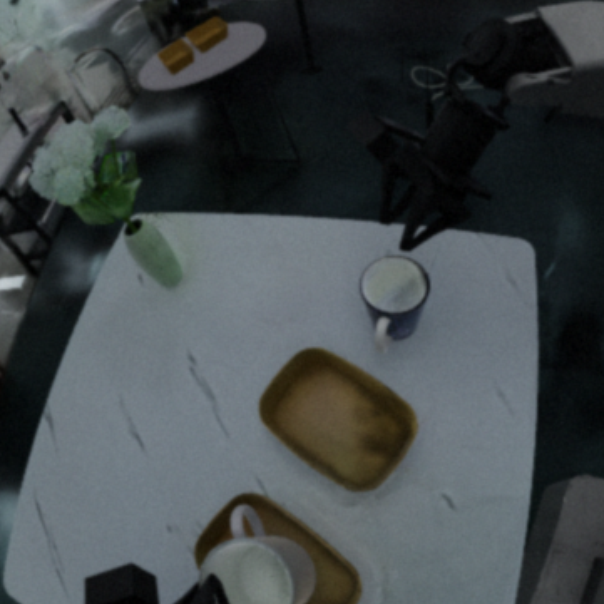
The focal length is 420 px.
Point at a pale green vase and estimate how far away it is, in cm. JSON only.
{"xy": [156, 250], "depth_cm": 52.8}
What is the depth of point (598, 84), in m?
0.281
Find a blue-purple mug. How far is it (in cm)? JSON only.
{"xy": [400, 281], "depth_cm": 50.9}
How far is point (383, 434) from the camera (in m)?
0.473
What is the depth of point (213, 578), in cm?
30.0
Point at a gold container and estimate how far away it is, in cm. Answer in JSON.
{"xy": [328, 425], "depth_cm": 48.5}
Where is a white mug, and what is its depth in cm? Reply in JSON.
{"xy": [271, 593], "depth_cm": 35.7}
